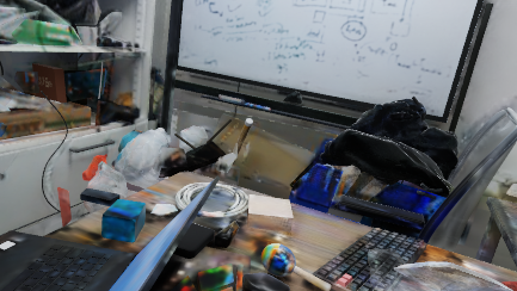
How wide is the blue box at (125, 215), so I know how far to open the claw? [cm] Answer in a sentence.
Measured across, the blue box at (125, 215) comes to 8.0 cm.
